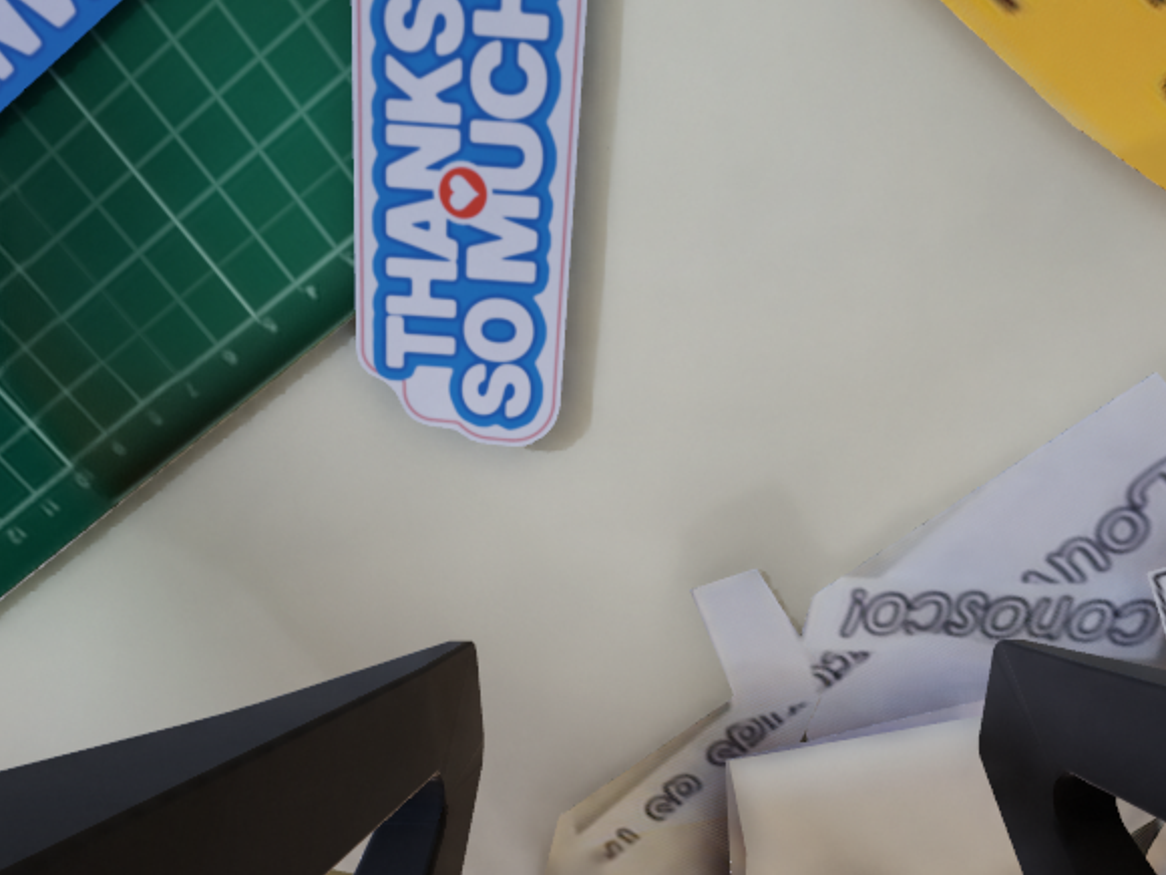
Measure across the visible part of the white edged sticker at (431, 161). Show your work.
Physical size ≈ 3.8 cm
Edge pixels: (354, 157), (574, 171)
Size in the image = √((574 - 354)² + (171 - 157)²) = 220 px
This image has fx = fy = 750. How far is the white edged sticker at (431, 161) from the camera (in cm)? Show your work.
Depth = focal length · physical size / size in the image = 750 · 3.8 / 220 = 13.0 cm
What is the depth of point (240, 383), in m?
0.141
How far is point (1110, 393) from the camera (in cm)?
14.3
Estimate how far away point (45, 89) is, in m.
0.127
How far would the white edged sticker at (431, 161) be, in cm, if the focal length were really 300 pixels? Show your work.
Depth = focal length · physical size / size in the image = 300 · 3.8 / 220 = 5.2 cm
